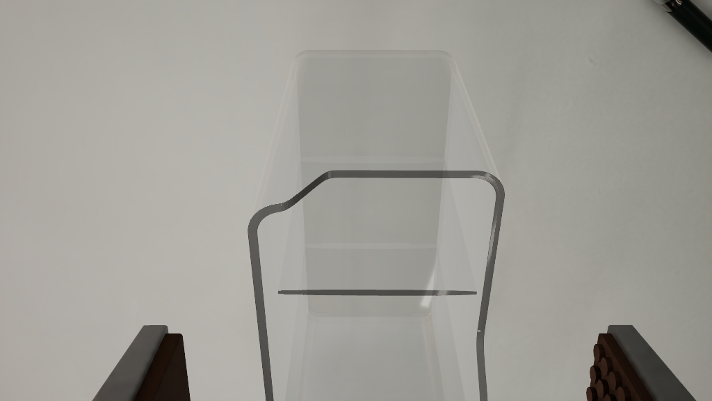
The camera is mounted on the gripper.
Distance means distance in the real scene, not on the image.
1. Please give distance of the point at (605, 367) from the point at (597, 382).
0.2 inches
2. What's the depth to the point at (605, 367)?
4.5 inches
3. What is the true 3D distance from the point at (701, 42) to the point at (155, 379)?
8.2 inches
